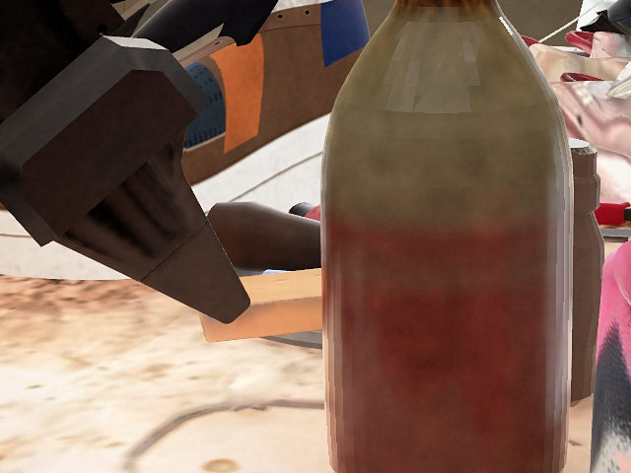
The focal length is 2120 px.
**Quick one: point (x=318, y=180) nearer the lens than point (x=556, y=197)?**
no

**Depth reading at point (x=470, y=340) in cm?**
59 centimetres, roughly.

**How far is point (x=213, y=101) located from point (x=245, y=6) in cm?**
approx 6 centimetres

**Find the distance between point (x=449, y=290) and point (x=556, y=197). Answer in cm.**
About 4 centimetres, straight-line.

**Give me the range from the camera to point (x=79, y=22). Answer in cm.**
I'd say 63 centimetres.

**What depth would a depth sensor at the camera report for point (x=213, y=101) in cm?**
Roughly 87 centimetres.

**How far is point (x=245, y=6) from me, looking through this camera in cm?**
The depth is 90 centimetres.

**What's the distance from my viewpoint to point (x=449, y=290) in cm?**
Its depth is about 59 centimetres.

